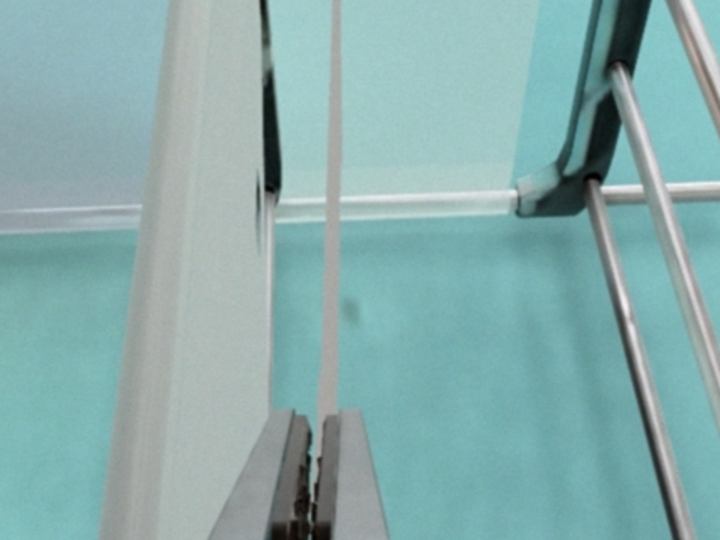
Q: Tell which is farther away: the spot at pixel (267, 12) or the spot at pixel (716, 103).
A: the spot at pixel (267, 12)
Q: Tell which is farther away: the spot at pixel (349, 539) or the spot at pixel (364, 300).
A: the spot at pixel (364, 300)
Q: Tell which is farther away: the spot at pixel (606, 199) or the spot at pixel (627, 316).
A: the spot at pixel (606, 199)
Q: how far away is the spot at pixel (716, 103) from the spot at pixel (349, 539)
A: 29.2 cm
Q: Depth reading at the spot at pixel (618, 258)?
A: 52.2 cm
